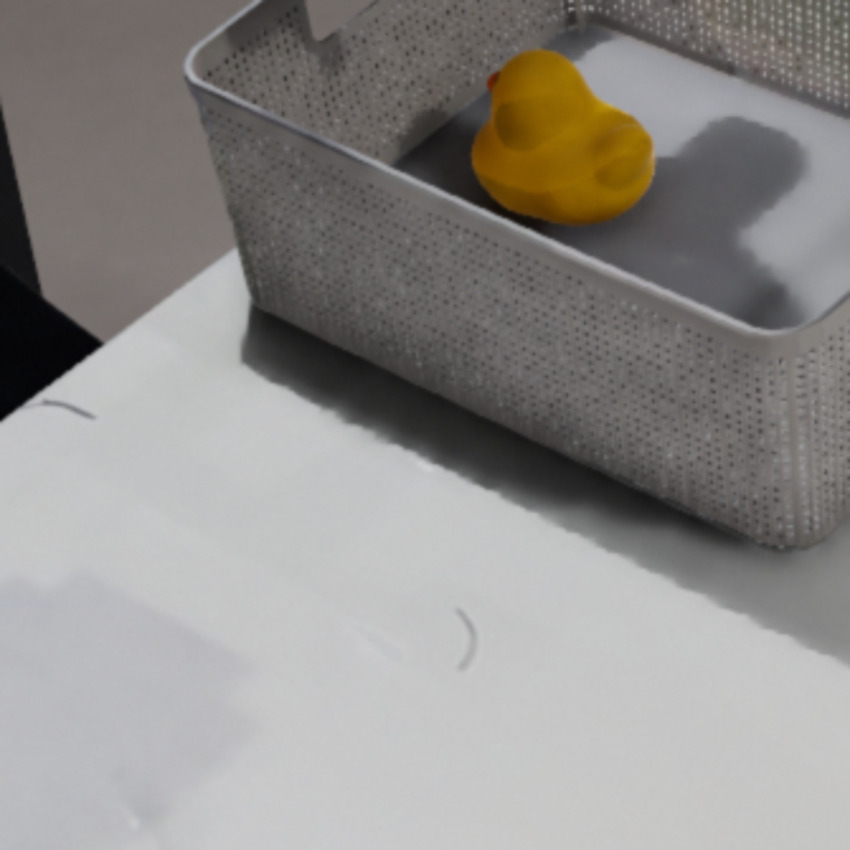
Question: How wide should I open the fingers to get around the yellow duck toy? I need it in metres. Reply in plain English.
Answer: About 0.08 m, judging by the image.

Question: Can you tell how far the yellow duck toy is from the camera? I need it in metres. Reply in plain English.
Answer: The yellow duck toy sits about 1.63 m away.

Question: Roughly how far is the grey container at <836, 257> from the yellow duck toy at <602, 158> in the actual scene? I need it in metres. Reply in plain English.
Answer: ~0.11 m

